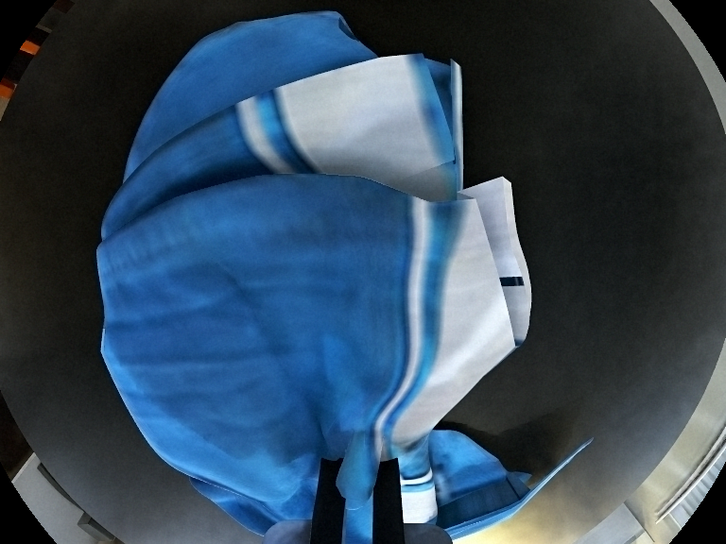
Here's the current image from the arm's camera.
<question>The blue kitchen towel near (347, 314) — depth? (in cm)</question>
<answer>The camera is 6.2 cm from the blue kitchen towel near (347, 314).</answer>
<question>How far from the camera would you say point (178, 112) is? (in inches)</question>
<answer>The depth is 2.5 in.</answer>
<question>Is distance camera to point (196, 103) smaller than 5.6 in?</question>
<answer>Yes</answer>
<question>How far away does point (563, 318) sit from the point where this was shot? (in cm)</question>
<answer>Its depth is about 10.2 cm.</answer>
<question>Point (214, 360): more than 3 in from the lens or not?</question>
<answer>No</answer>
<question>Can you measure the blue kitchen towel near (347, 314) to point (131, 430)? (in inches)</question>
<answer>approx 6.2 in</answer>
